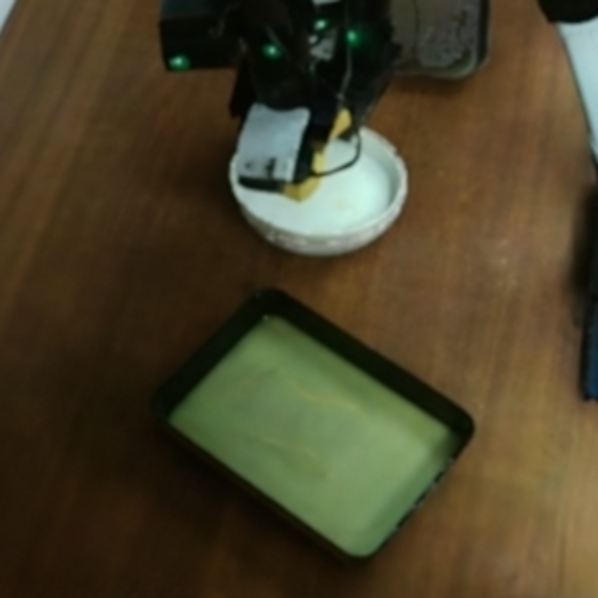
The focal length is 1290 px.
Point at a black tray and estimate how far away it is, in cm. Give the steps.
Pixel: (282, 379)
Endpoints: (205, 341), (425, 500)
Span in the image = √((425 - 205)² + (500 - 341)²) = 271 px
Real span ≈ 26.5 cm
Distance = focal length · real span / span in the image = 1290 · 26.5 / 271 = 126.1 cm
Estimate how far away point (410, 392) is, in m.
1.251
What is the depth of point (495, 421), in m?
1.259
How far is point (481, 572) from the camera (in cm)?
117.1
